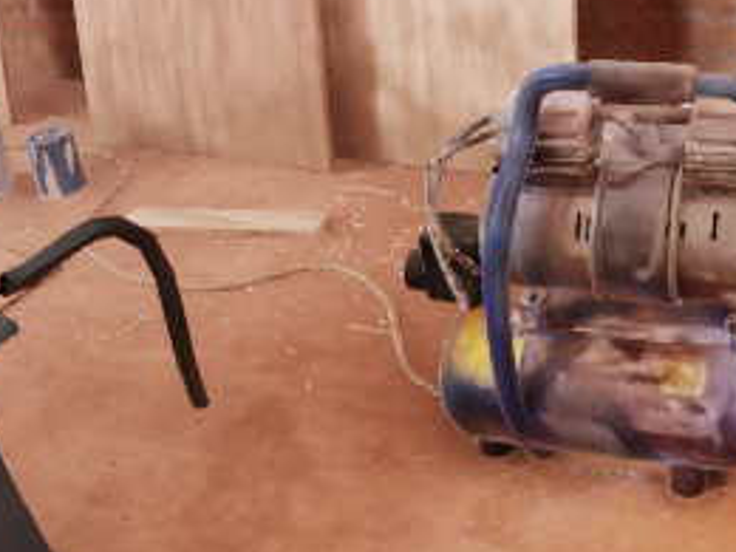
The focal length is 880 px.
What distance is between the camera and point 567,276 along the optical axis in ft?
2.562

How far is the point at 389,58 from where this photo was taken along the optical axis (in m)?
1.608

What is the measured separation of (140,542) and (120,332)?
0.457 m

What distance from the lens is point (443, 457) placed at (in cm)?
98.4

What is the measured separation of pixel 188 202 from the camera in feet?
5.603

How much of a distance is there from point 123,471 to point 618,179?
68.6 centimetres

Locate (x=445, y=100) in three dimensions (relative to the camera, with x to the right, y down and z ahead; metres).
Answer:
(0.139, -0.317, 1.574)

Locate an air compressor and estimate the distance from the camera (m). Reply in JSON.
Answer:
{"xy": [655, 273], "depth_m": 0.729}

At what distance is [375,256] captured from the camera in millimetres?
1406

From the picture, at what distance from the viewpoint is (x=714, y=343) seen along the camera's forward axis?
77.3 cm

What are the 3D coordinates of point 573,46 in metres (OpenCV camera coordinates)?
(0.335, -0.377, 1.389)

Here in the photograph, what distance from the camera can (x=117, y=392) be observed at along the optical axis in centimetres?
119.6

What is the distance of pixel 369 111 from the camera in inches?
66.26
